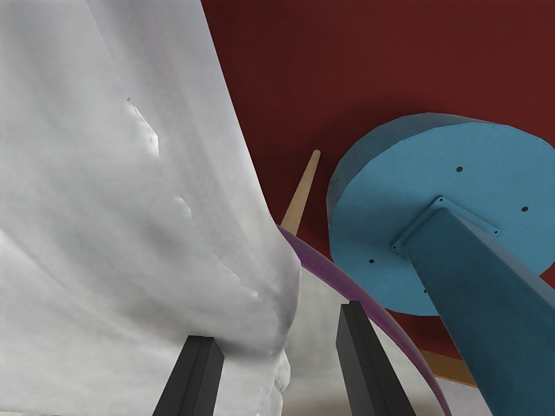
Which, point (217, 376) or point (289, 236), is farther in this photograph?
point (289, 236)

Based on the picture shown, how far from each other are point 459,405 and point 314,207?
3.362ft

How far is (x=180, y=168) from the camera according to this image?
1.65 inches

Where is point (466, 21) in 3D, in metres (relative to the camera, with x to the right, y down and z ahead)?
(0.502, -0.496, 0.655)

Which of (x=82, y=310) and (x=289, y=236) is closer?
(x=82, y=310)

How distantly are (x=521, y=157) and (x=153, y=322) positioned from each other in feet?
2.376

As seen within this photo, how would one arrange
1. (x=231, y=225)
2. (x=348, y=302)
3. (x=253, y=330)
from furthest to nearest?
(x=348, y=302)
(x=253, y=330)
(x=231, y=225)

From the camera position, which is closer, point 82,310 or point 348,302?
point 82,310

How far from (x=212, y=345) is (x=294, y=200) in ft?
1.611

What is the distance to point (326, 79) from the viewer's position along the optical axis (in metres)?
0.761

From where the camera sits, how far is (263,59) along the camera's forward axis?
76.0 cm

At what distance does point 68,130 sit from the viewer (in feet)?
0.117

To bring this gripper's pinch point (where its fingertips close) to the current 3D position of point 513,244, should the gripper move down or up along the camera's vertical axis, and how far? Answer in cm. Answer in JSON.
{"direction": "down", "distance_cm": 4.3}

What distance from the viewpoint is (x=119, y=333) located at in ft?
0.313

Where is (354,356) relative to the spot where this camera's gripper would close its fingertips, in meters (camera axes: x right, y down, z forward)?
(0.022, 0.000, -0.020)

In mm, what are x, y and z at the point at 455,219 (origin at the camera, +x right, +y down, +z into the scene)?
(380, 25, 525)

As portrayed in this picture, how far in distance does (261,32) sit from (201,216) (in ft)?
2.823

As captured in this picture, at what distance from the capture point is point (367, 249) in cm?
67.2

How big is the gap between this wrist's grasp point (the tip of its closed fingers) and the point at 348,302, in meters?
0.083

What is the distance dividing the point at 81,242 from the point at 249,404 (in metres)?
0.132

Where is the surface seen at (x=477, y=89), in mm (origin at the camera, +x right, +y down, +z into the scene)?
(581, -346, 716)

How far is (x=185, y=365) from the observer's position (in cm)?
6.9

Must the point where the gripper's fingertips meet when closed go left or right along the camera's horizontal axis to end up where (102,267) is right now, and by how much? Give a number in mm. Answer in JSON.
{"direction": "left", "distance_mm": 39}

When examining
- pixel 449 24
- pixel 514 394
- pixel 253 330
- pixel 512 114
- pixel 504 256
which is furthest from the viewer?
pixel 512 114

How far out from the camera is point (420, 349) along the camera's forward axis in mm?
1207

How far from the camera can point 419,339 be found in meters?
1.181

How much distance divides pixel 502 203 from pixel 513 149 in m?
0.126
